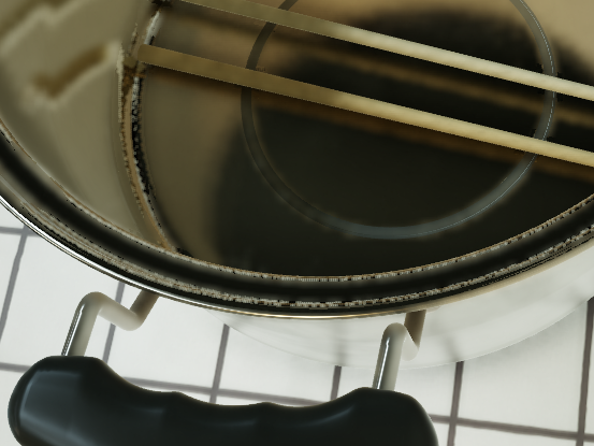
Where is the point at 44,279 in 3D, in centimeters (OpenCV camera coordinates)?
(-8.7, 2.0, 38.0)

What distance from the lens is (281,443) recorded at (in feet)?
0.626

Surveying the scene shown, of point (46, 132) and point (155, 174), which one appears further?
point (155, 174)

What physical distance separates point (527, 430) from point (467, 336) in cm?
5.4

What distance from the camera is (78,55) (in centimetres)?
36.2

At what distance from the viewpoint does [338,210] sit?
365mm

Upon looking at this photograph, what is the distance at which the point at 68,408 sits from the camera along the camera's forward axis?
0.659ft

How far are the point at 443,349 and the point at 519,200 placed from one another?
7.1 centimetres

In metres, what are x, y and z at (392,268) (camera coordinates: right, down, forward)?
(0.032, 0.015, 0.355)

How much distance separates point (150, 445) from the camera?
0.195 metres

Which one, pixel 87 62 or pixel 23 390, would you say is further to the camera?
pixel 87 62

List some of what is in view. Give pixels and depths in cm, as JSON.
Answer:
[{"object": "wooden chopstick", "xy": [202, 70], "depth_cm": 38.3}]

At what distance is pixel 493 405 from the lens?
13.20 inches

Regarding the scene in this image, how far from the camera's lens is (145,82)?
396mm

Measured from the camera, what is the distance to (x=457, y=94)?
37.0 centimetres

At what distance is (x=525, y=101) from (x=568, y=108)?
0.015 metres

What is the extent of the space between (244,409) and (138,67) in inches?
8.89

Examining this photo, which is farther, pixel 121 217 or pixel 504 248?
pixel 121 217
